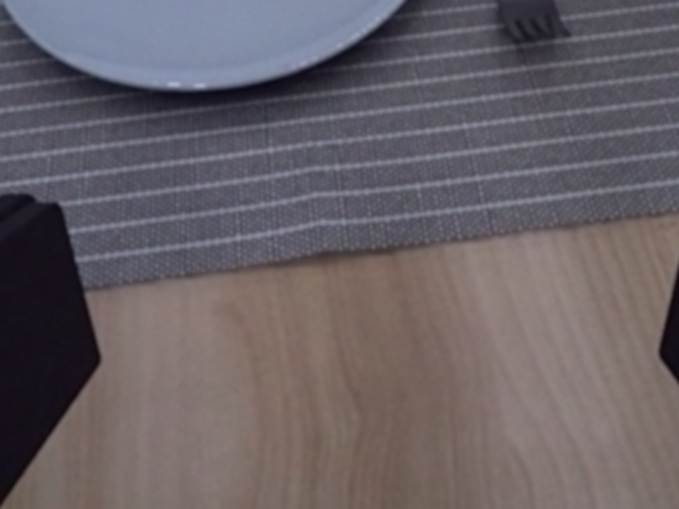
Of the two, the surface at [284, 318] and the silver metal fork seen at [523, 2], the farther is the silver metal fork seen at [523, 2].
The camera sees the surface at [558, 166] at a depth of 24.0 centimetres.
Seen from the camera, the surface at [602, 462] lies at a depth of 19.2 centimetres.
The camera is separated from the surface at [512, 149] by 24.5 centimetres.
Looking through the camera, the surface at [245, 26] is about 27.3 centimetres away.
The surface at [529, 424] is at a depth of 20.0 centimetres.
